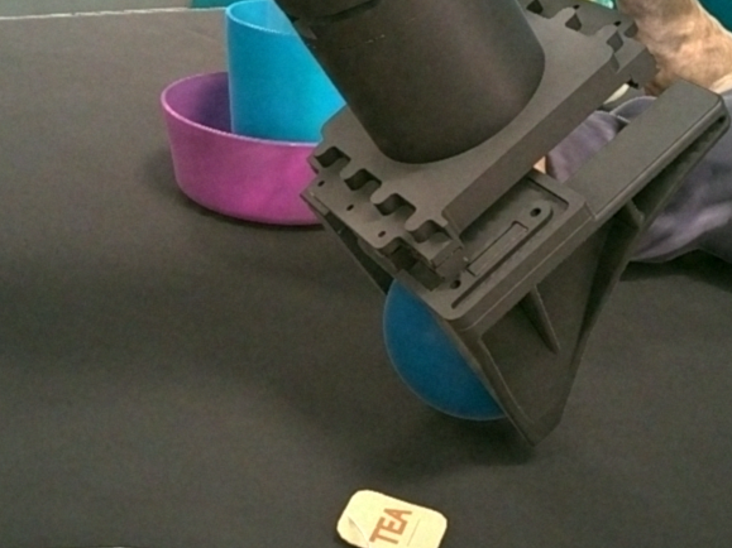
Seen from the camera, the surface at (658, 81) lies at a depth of 65.4 centimetres.
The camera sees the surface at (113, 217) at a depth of 54.8 centimetres.
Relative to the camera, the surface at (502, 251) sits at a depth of 32.9 centimetres.
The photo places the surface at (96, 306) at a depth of 46.8 centimetres.
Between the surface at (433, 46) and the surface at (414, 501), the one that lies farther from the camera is the surface at (414, 501).
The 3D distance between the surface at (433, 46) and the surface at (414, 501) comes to 14.2 centimetres.
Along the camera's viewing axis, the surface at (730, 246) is 53.3 centimetres out.
